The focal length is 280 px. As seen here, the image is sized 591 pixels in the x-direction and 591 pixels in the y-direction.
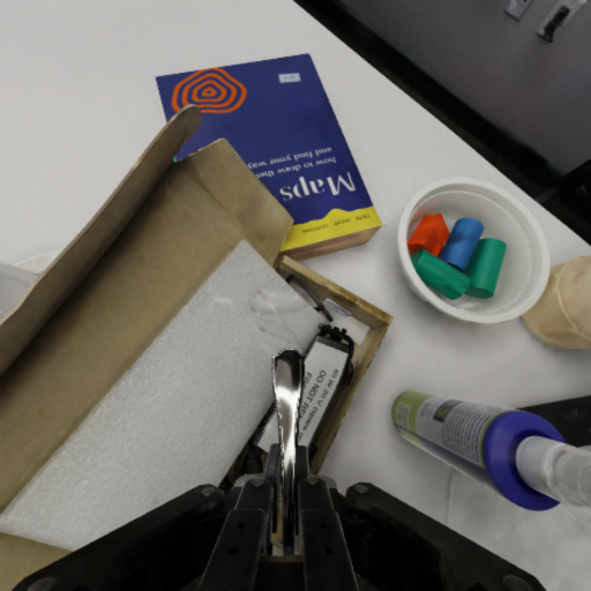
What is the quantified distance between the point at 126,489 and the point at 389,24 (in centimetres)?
188.5

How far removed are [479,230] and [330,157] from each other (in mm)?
182

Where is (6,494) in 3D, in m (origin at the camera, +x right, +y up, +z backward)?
(-0.173, -0.119, -0.165)

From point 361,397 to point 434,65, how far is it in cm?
165.6

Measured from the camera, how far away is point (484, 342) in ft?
1.030

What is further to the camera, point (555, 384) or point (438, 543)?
point (555, 384)

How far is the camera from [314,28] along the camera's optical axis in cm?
40.8

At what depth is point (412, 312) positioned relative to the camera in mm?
316

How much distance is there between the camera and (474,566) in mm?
71

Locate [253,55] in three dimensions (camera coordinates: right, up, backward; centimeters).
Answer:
(-5.9, 33.6, -38.8)

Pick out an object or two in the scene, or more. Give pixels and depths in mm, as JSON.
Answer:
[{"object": "blue block", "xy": [463, 247], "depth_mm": 298}, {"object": "green block", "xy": [489, 252], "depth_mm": 293}]

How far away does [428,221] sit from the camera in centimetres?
30.9

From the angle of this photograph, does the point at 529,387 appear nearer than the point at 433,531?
No

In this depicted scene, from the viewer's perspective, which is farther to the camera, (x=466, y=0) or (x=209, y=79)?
(x=466, y=0)

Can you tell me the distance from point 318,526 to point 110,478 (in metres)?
0.174

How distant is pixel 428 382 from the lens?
29.9cm

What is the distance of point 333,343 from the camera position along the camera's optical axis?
0.263 metres

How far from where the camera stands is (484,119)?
130.1cm
